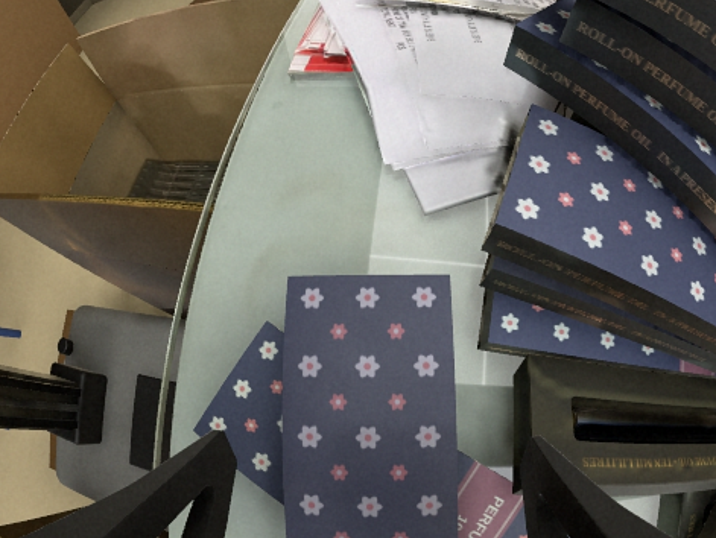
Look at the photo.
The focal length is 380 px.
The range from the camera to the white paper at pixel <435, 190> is 0.20 m.
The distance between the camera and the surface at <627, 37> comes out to 0.08 m.
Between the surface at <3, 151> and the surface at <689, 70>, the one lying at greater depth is the surface at <3, 151>.
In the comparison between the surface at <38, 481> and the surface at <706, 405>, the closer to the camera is the surface at <706, 405>.
